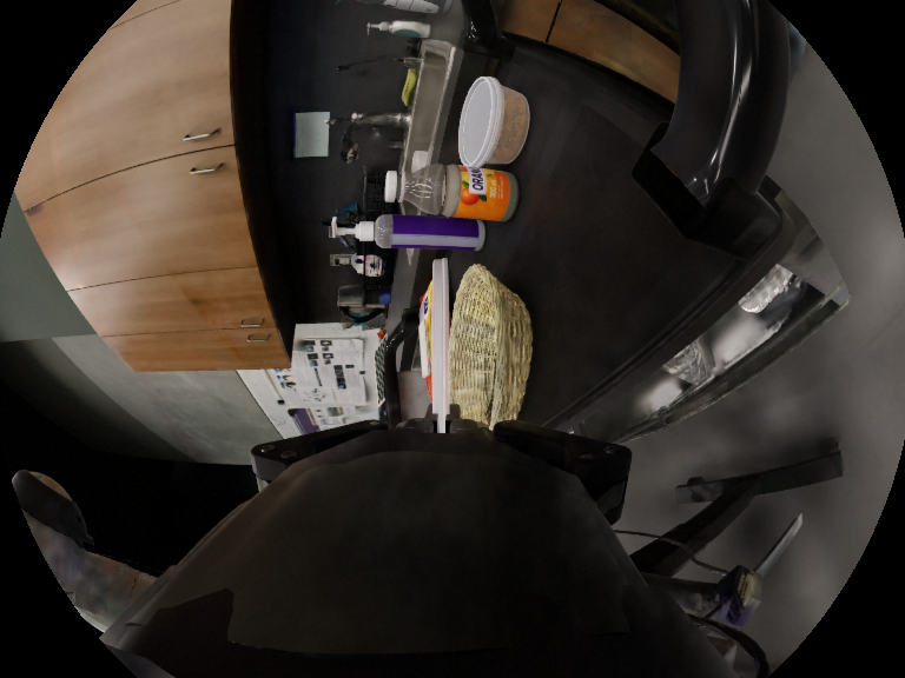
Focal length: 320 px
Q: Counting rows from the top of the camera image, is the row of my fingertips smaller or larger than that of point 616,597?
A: The row number is smaller for the fingertips.
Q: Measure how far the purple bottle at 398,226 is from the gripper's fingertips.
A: The purple bottle at 398,226 sits 29.8 centimeters from the gripper's fingertips.
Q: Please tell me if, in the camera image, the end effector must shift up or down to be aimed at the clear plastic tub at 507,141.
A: As shown by the wrist cam, the gripper reaches the clear plastic tub at 507,141 in aim by moving up.
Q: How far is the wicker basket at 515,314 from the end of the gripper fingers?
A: The Euclidean distance from the gripper fingertips to the wicker basket at 515,314 is 15.5 centimeters.
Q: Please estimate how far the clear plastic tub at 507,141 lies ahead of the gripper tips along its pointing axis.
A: The forward offset of the clear plastic tub at 507,141 from the gripper's fingertips along the approach axis is 12.7 centimeters.
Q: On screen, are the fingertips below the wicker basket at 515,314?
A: Yes.
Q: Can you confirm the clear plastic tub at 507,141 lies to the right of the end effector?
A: Yes
